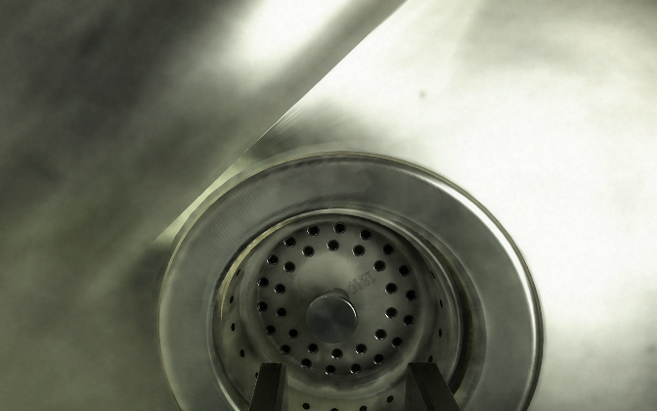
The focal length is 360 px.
Looking at this photo, what's the depth of the spot at pixel (x=579, y=87)?
Options: 9.3 centimeters | 16.9 centimeters
9.3 centimeters
distance from camera to the spot at pixel (x=175, y=214)?
Options: 10.5 centimeters | 5.3 centimeters
10.5 centimeters
Judge whether the spot at pixel (x=134, y=357) lies more than 30 centimeters away from the camera.
Options: Yes | No
No
What's the 3D distance the spot at pixel (x=574, y=251) to the spot at pixel (x=221, y=229)?
Options: 10.2 centimeters | 5.1 centimeters
10.2 centimeters
Could you check which is nearer to the camera, the spot at pixel (x=342, y=283) or the spot at pixel (x=484, y=33)?
Options: the spot at pixel (x=484, y=33) | the spot at pixel (x=342, y=283)
the spot at pixel (x=484, y=33)
